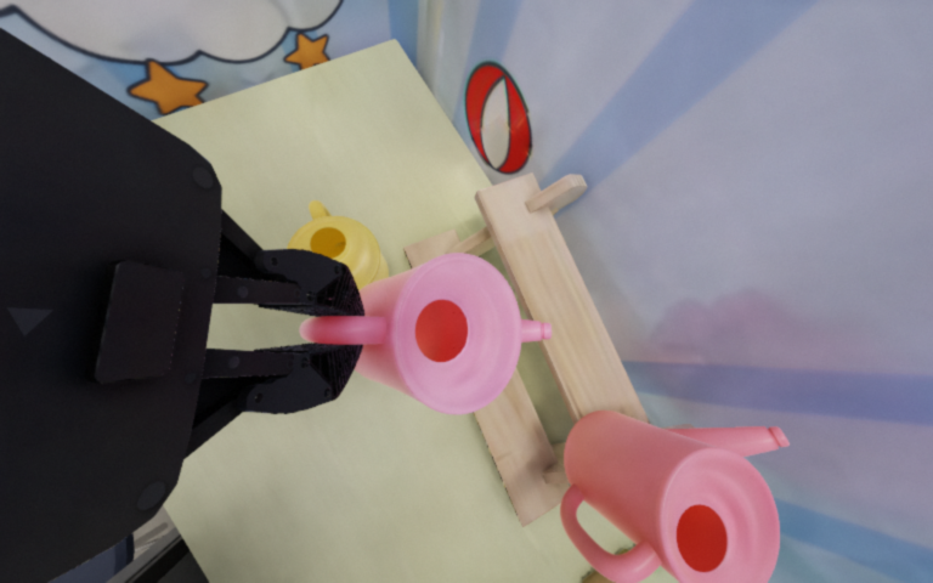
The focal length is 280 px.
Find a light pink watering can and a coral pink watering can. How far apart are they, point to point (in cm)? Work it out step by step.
Light pink watering can: at (435, 349), depth ≈ 28.7 cm
Coral pink watering can: at (671, 518), depth ≈ 18.7 cm
Difference across the image ≈ 19.0 cm
Depth difference = 28.7 - 18.7 = 10.0 cm
Straight-line distance = √(difference across the image² + depth difference²) = √(19.0² + 10.0²) = 21.5 cm
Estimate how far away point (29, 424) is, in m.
0.041
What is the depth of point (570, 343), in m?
0.319
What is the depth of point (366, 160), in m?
0.449
